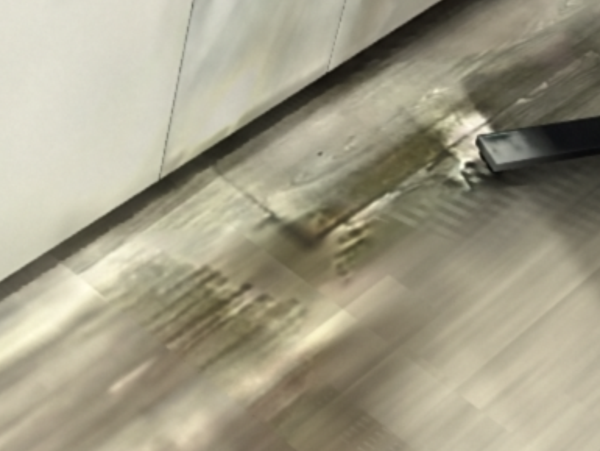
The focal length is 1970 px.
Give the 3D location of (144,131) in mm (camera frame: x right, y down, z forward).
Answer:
(-222, -134, 2811)

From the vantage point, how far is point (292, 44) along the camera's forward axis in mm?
3029

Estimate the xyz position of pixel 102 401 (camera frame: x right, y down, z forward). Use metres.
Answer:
(-0.270, 0.241, 2.689)

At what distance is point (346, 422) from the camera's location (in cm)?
274.8

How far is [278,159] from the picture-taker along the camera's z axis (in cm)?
311.0

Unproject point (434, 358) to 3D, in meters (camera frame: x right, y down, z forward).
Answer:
(0.192, 0.191, 2.868)

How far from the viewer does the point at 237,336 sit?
2.82 meters

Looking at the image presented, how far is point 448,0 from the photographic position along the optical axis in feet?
11.46

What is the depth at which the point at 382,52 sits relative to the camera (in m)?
3.35

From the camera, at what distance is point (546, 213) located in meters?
3.14

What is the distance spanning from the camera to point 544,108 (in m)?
3.33

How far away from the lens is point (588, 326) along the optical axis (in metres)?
2.97

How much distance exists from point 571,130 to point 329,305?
552mm
